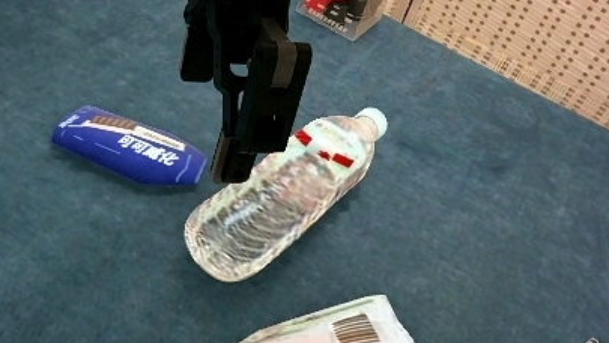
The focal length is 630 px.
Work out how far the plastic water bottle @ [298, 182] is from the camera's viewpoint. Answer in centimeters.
46.5 centimeters.

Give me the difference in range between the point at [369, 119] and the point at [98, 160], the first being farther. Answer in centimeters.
8.9 centimeters.

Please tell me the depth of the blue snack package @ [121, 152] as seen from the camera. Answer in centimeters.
49.2 centimeters.

